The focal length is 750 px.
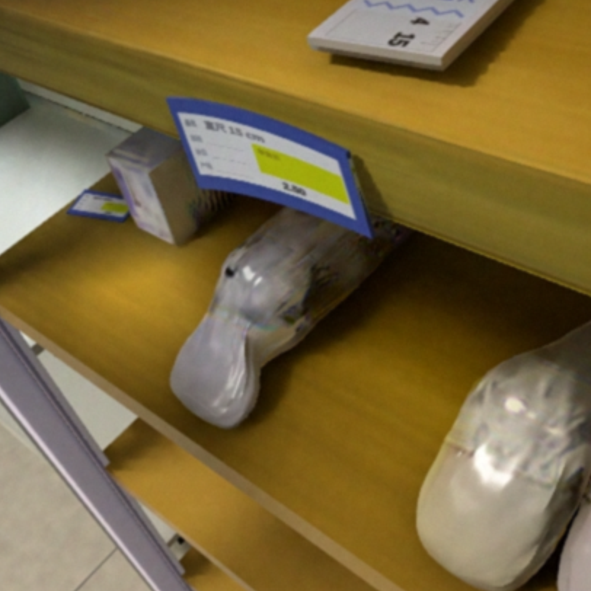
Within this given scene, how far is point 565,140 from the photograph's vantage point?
0.146 metres

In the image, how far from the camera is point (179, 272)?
1.867ft

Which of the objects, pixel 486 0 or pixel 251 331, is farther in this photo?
pixel 251 331

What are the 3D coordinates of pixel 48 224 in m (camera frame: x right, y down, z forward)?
(-0.212, -0.061, 0.646)

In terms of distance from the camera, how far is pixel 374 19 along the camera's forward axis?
0.581 feet

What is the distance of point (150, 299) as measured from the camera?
55.5cm

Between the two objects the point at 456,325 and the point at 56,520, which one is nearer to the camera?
the point at 456,325

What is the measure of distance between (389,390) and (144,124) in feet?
0.881

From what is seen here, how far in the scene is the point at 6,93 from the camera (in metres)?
1.009

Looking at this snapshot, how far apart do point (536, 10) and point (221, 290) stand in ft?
1.010

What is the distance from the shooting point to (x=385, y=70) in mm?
177

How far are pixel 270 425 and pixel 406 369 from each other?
0.091 m

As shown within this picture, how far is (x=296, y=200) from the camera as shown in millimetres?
188

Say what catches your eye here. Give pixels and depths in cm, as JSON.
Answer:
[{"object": "blue bordered price tag", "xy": [316, 173], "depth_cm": 18.0}, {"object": "white ruler", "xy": [457, 3], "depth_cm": 17.5}]

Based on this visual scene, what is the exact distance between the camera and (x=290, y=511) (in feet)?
1.360

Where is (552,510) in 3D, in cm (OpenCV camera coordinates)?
(11.6, 9.7, 33.8)

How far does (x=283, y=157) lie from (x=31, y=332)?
0.442 meters

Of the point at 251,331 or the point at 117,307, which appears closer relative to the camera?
the point at 251,331
